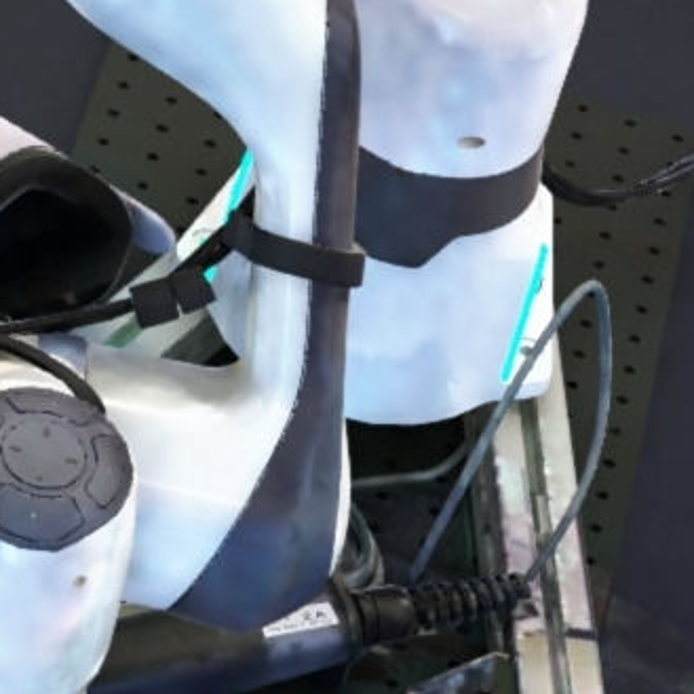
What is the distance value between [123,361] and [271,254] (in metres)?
0.077

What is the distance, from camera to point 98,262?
2.645 m

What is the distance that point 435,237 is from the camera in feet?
8.590

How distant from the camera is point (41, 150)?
261.3cm

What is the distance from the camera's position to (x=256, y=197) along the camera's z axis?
220.8cm

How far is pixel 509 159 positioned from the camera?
260.9 cm

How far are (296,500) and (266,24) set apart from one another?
0.607ft

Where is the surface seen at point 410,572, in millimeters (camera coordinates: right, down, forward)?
(28, 101, 2587)

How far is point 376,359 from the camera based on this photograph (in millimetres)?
2659

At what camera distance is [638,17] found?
3.082 m

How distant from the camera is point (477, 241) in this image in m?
2.636

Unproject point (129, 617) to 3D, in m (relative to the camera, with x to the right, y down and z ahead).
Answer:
(-0.096, 0.119, 2.537)

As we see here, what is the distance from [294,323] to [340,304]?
0.063 feet

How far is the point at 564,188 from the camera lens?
277.1 cm

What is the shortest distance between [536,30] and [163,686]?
335mm

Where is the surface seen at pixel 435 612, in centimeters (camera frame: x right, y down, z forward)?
(4.0, 11.9, 258.7)
